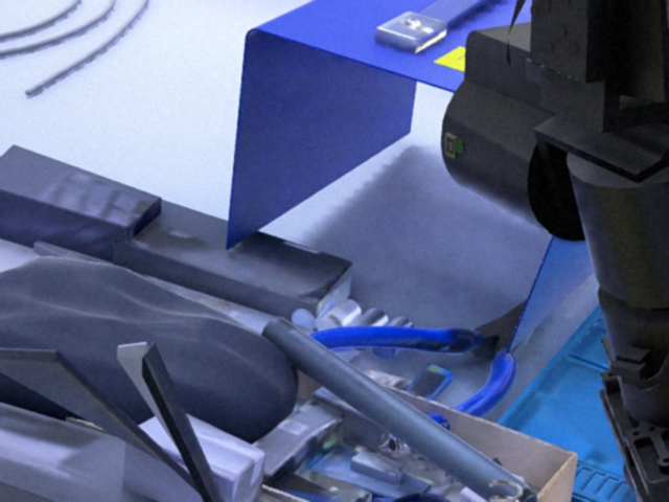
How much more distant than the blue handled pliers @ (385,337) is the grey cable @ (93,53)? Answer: 329 mm
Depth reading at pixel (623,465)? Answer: 849 mm
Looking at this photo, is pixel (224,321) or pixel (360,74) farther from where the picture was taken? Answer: Pixel (360,74)
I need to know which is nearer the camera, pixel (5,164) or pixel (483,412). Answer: Pixel (483,412)
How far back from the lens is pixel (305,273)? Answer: 985 mm
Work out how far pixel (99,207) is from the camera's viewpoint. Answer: 1014 mm
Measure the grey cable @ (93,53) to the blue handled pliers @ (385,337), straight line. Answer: 415 mm
